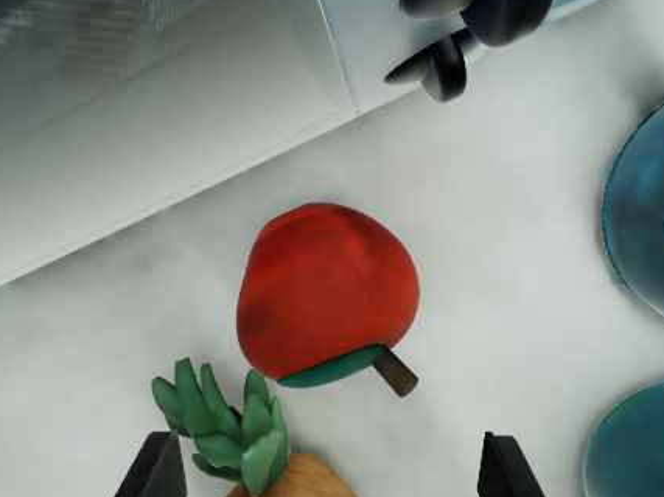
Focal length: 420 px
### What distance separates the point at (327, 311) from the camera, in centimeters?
The camera is 15.2 centimeters from the point at (327, 311).

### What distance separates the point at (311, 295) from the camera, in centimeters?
The camera is 15.3 centimeters from the point at (311, 295).

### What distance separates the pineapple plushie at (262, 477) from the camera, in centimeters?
The camera is 19.5 centimeters from the pineapple plushie at (262, 477).

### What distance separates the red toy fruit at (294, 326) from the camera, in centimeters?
The camera is 15.3 centimeters from the red toy fruit at (294, 326).

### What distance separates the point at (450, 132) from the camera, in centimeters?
The camera is 20.9 centimeters from the point at (450, 132).

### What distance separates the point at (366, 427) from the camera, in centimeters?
The camera is 24.1 centimeters from the point at (366, 427).

